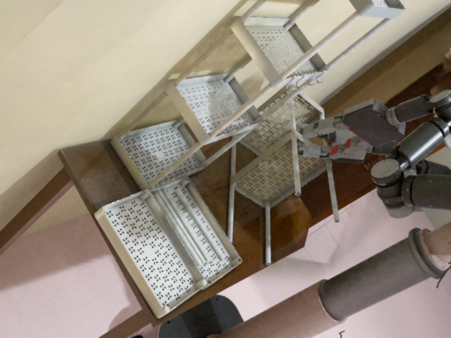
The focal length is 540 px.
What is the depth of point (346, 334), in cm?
326.6
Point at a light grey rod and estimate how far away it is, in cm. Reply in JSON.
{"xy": [328, 168], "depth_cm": 181.0}
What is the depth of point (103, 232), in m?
1.411
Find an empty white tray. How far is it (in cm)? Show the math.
Position in the image: (184, 260)
Opposite edges: (119, 200), (183, 301)
Apparent span = √((183 − 119)² + (301 − 200)²) = 120 px
Actual span ≈ 33.1 cm
Depth = focal length × actual span / apparent span = 540 × 33.1 / 120 = 148.9 cm
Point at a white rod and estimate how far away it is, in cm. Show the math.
Position in the image: (222, 257)
Opposite edges: (177, 189), (223, 259)
Apparent span = √((223 − 177)² + (259 − 189)²) = 84 px
Actual span ≈ 25.9 cm
Depth = focal length × actual span / apparent span = 540 × 25.9 / 84 = 166.5 cm
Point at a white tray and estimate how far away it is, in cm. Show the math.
Position in the image: (233, 256)
Opposite edges: (172, 181), (222, 276)
Apparent span = √((222 − 172)² + (276 − 181)²) = 107 px
Actual span ≈ 33.4 cm
Depth = focal length × actual span / apparent span = 540 × 33.4 / 107 = 168.6 cm
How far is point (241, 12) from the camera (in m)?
1.354
